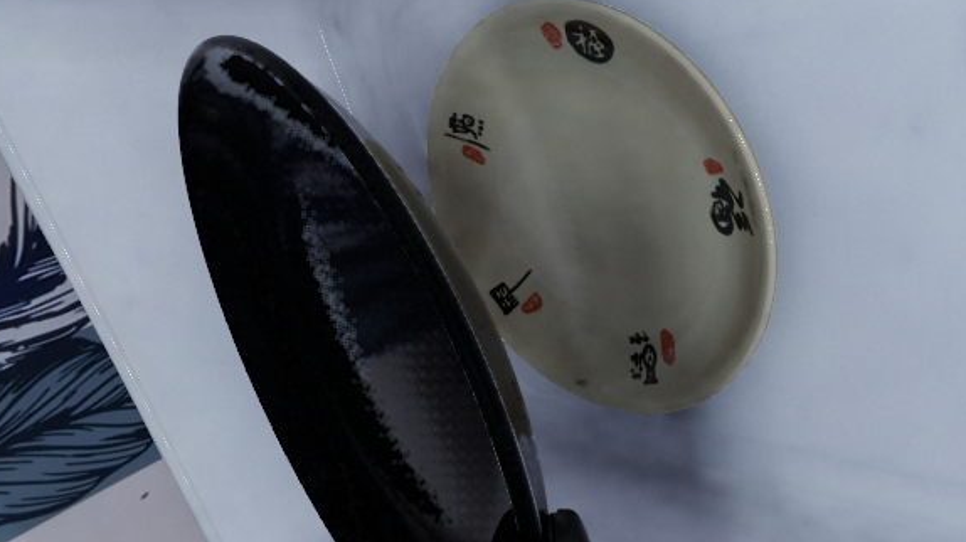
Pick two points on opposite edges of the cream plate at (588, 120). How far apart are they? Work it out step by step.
Actual span ≈ 14.4 cm
Edges: (501, 7), (710, 397)
Apparent span = √((710 − 501)² + (397 − 7)²) = 442 px
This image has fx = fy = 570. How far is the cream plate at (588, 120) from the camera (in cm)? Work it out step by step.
Depth = focal length × actual span ÷ apparent span = 570 × 14.4 ÷ 442 = 18.6 cm
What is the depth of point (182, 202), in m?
0.250
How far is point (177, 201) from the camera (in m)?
0.248
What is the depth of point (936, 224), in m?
0.143
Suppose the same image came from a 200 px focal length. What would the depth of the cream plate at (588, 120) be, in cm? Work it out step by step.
Depth = focal length × actual span ÷ apparent span = 200 × 14.4 ÷ 442 = 6.5 cm
